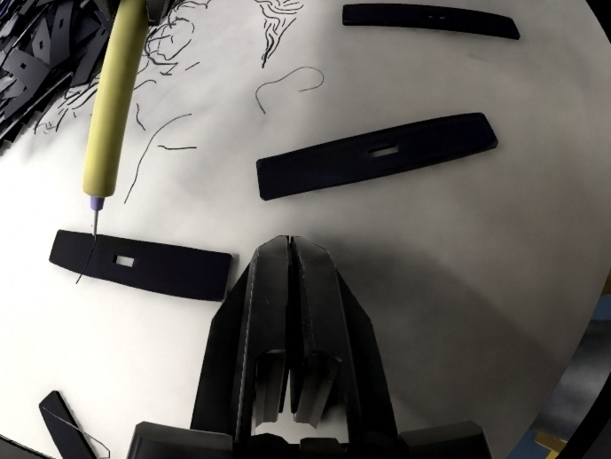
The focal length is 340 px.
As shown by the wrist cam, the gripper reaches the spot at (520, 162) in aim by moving up.
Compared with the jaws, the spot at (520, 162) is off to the right.
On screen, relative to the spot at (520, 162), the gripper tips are lower.
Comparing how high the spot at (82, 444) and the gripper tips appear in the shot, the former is lower.
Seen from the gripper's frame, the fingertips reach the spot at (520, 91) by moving 0.103m right, 0.049m up and 0.041m forward.
